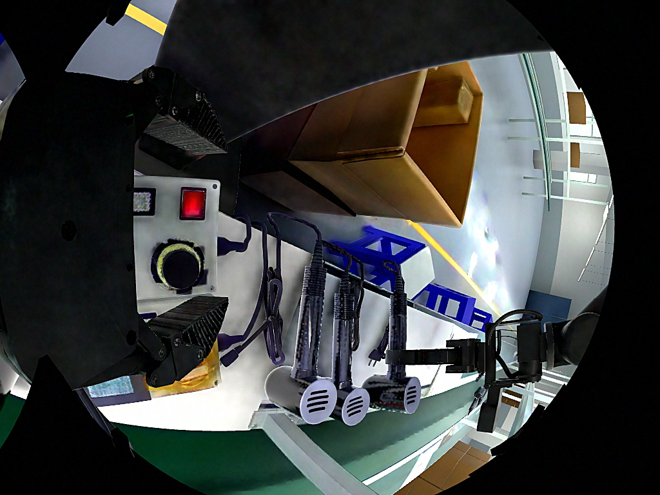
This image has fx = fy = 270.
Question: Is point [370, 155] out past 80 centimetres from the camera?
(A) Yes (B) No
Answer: B

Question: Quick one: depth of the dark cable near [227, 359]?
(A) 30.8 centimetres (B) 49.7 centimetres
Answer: A

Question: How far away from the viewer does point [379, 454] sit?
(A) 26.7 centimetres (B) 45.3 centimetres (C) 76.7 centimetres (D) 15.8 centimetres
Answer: C

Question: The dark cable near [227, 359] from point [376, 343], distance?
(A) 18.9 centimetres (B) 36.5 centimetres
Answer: B

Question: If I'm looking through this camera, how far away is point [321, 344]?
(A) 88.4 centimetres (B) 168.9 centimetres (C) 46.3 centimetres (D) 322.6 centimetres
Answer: C

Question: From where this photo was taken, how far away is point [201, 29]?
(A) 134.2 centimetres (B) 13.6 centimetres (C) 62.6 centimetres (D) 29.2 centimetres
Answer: B

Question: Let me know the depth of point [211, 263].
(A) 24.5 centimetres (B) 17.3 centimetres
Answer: A

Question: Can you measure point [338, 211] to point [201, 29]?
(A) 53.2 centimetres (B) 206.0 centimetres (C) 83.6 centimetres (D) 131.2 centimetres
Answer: C

